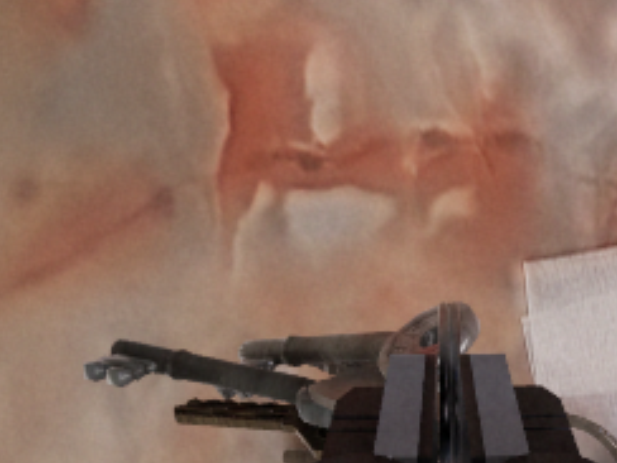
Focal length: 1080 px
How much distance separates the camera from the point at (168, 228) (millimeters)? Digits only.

327

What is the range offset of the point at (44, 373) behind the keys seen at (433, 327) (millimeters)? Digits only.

193

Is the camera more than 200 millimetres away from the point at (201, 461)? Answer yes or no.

yes

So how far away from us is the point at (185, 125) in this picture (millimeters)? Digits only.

316

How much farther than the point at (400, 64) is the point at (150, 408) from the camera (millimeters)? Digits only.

75

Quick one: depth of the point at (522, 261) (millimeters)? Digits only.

259

